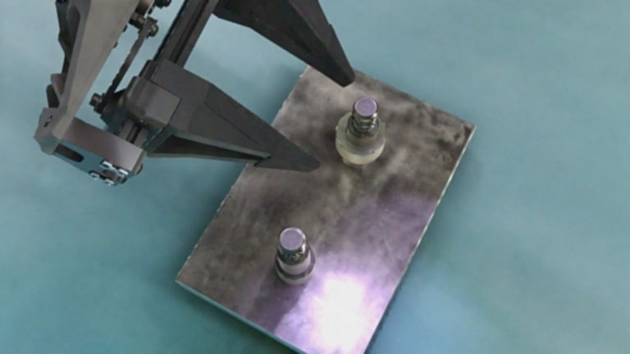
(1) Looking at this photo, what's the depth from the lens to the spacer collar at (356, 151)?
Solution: Approximately 11.8 inches.
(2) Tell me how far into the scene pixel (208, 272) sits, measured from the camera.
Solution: Approximately 12.0 inches.
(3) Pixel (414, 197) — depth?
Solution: Approximately 12.5 inches.
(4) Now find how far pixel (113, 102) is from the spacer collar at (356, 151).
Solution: Approximately 4.5 inches.
